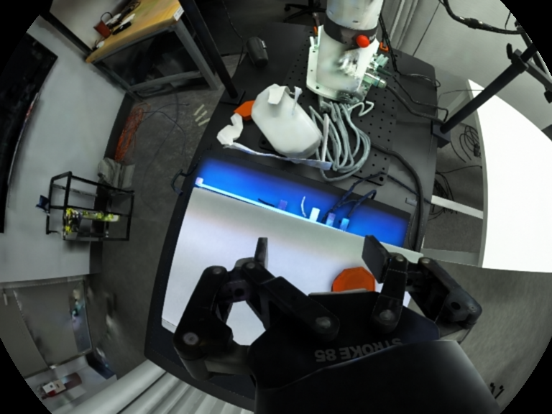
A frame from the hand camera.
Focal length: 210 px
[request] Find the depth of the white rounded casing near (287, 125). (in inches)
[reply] About 14.7 in
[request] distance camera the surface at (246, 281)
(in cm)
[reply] About 10.8 cm
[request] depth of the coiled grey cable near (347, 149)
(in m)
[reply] About 0.409 m
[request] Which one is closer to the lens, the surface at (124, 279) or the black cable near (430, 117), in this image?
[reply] The black cable near (430, 117)
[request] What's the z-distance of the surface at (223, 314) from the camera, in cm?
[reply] About 10.9 cm
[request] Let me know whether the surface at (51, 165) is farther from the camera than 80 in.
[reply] No
